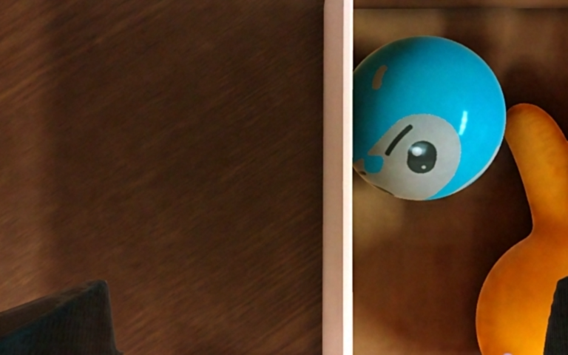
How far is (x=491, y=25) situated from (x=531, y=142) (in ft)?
0.186

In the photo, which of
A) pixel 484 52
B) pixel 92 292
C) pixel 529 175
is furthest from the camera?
pixel 484 52

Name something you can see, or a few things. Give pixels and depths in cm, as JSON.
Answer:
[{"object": "blue ball", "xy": [418, 129], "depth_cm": 17.7}]

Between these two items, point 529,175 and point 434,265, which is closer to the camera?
point 529,175

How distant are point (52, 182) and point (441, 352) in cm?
17.9

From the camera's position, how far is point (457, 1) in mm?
222

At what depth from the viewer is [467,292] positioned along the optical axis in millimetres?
235

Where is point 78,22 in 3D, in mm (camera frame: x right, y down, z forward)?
(-86, -65, 235)

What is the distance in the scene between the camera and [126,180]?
23.6cm

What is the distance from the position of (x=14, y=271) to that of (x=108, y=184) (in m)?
0.054

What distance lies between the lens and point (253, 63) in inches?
9.26

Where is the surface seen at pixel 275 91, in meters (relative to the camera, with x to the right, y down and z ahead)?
(-0.004, -0.036, 0.235)

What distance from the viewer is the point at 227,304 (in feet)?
0.779

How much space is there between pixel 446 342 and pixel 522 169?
0.260 ft

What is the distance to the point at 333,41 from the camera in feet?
0.546

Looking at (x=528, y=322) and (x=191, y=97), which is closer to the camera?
(x=528, y=322)

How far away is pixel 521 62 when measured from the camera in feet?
0.764

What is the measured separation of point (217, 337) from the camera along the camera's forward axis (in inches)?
9.36
